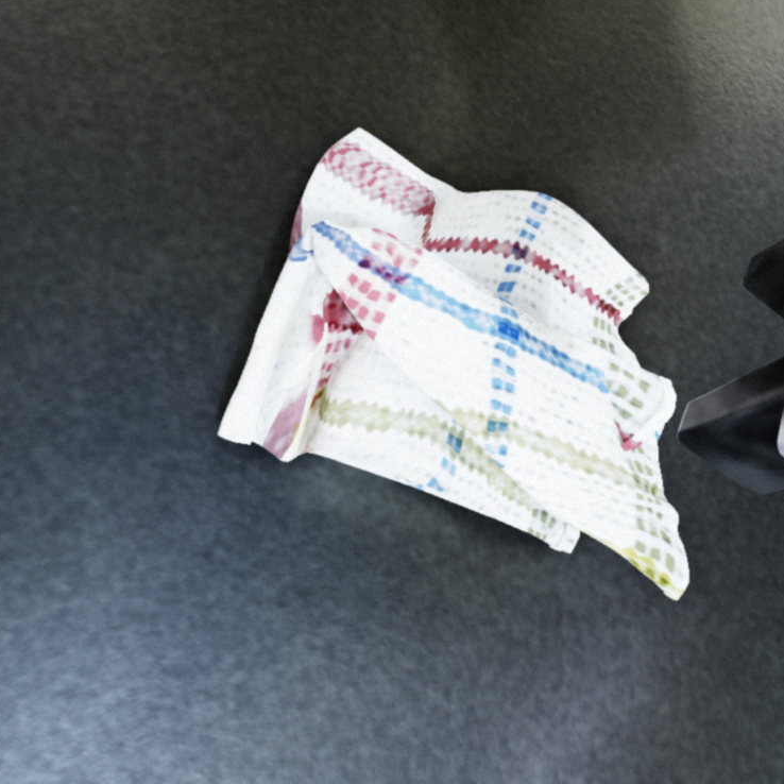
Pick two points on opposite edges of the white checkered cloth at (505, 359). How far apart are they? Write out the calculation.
True size ≈ 12.1 cm
Edge pixels: (278, 279), (669, 418)
Size in the image = √((669 − 278)² + (418 − 279)²) = 415 px
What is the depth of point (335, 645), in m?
0.234
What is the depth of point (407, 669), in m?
0.239
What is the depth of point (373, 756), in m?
0.229
